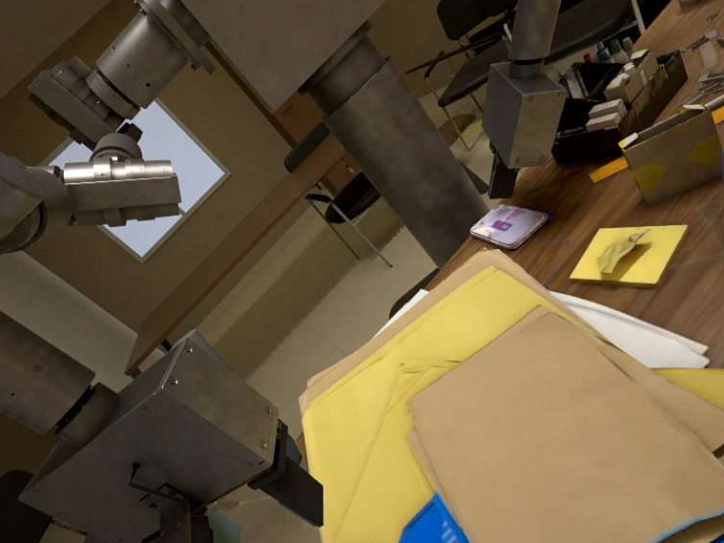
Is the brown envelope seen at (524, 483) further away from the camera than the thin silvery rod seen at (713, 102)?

No

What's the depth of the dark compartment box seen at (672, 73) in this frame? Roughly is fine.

56 cm

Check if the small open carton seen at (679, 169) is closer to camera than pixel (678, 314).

No

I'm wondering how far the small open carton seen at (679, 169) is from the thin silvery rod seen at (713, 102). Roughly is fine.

15 cm

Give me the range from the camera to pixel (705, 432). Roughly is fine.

24 cm

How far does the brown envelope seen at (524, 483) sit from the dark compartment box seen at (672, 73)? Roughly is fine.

58 cm

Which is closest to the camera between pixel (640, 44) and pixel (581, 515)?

Pixel (581, 515)

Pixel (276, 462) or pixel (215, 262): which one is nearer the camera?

Pixel (276, 462)

